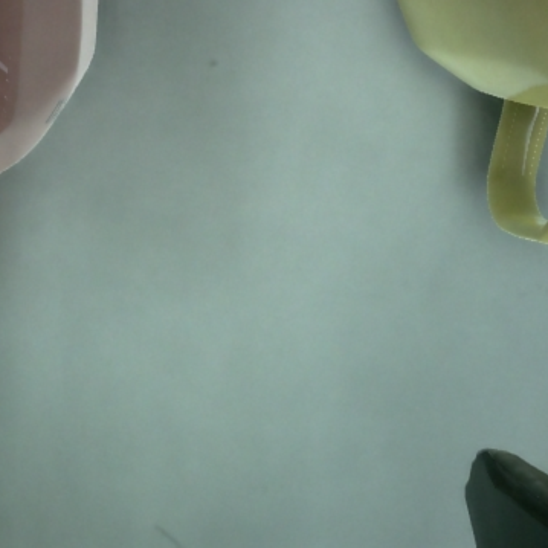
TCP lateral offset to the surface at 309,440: right: 3.3 centimetres
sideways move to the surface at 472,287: right: 8.7 centimetres
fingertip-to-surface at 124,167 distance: 15.2 centimetres
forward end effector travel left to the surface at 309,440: 9.9 centimetres
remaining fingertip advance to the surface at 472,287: 12.8 centimetres
